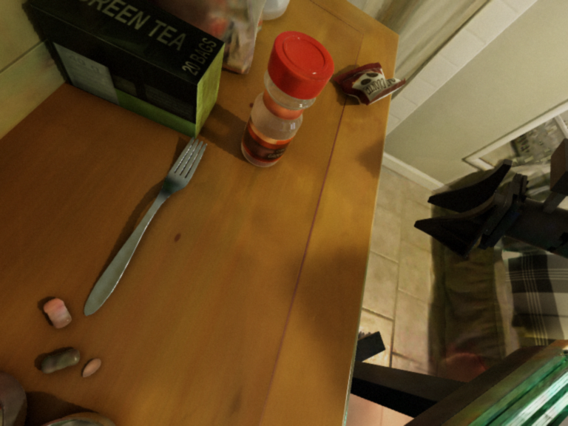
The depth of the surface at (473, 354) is 1.23 m.
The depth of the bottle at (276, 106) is 0.23 m.
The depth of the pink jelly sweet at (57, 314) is 0.19 m.
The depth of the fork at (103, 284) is 0.21 m.
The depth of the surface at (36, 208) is 0.22 m.
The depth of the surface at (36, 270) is 0.20 m.
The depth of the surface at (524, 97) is 1.14 m.
